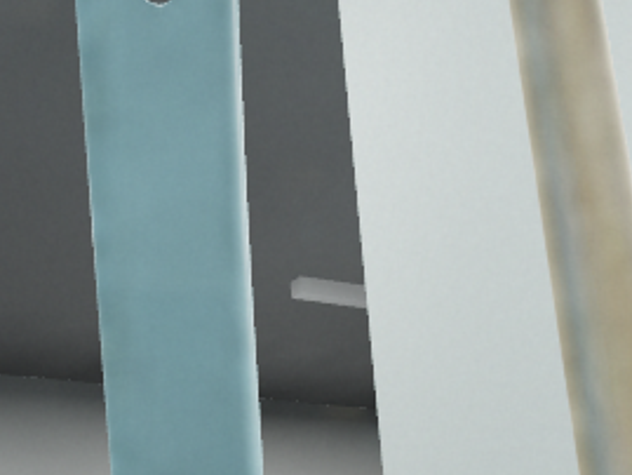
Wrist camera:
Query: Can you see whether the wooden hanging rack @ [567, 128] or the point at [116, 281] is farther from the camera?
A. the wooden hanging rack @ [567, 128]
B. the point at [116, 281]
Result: A
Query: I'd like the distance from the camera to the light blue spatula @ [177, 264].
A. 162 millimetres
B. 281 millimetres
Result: A
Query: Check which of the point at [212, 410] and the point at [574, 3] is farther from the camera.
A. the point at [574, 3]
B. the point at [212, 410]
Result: A
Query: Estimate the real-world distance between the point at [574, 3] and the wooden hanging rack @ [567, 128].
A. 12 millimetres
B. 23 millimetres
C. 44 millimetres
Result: B
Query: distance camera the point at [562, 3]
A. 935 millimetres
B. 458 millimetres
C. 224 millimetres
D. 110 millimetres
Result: C
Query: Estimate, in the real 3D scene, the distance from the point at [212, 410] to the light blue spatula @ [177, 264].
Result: 20 millimetres
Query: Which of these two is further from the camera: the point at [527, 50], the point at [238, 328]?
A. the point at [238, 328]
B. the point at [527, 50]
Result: B
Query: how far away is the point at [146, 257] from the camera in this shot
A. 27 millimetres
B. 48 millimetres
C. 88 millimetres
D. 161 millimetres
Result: D
